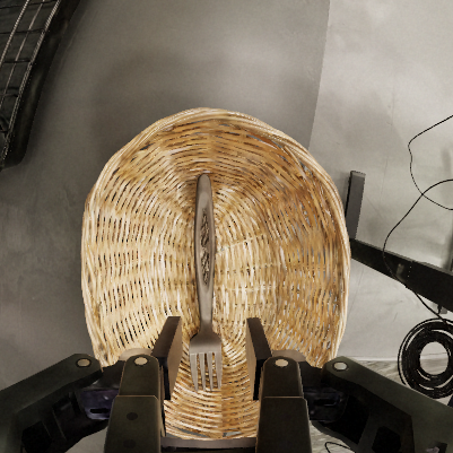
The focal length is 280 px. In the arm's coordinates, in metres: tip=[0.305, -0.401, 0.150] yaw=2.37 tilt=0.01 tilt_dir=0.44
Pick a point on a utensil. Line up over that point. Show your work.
Utensil: at (203, 218)
Spot straight below the gripper: (214, 287)
Offset right in the picture: about -0.007 m
Offset up in the picture: about 0.052 m
Picture right, in the arm's axes = (cos(yaw), sin(yaw)) = (cos(2.37), sin(2.37)) = (-0.717, 0.697)
Picture up, in the arm's axes = (-sin(yaw), cos(yaw)) = (-0.697, -0.717)
Move = offset right * picture right + offset up * picture up = -0.007 * (-0.717, 0.697) + 0.052 * (-0.697, -0.717) = (-0.031, -0.042) m
Goal = tip + move = (0.305, -0.401) + (-0.031, -0.042) = (0.274, -0.443) m
Distance to move = sqrt((-0.031)^2 + (-0.042)^2) = 0.052 m
Already lined up (within 0.02 m)? 0.052 >= 0.02, so no
